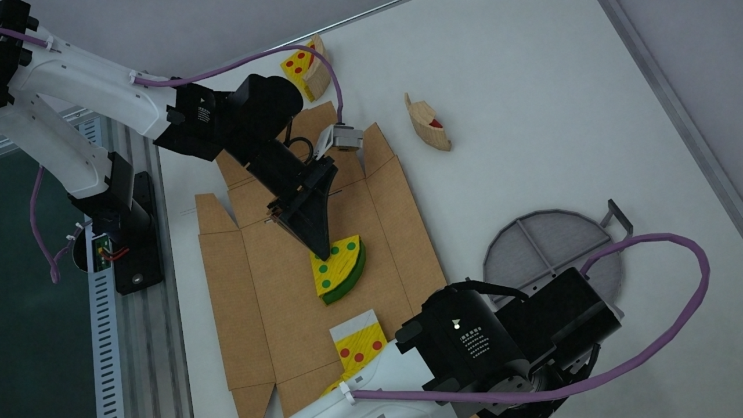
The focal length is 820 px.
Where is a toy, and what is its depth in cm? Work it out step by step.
Location: (333, 273)
Opposite edges: (314, 279), (366, 263)
Apparent size = √((366 − 314)² + (279 − 263)²) = 54 px
Real size ≈ 7.5 cm
Depth = focal length × real size / apparent size = 820 × 7.5 / 54 = 113.9 cm
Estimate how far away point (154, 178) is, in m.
1.269
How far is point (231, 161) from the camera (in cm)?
118.0
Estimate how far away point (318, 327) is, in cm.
106.2
